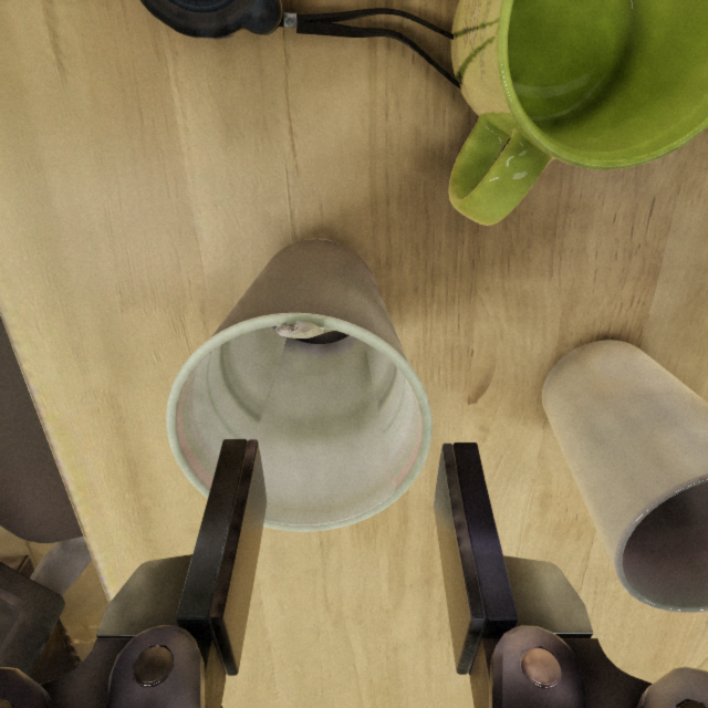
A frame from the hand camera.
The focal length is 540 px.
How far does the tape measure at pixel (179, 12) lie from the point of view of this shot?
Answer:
21.5 cm.
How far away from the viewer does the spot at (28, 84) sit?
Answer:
25.7 cm.
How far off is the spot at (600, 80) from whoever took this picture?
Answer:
24.9 cm.
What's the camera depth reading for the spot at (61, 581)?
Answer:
74.2 cm.
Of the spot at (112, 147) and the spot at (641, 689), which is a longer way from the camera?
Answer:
The spot at (112, 147).
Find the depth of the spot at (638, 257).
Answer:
30.0 cm.
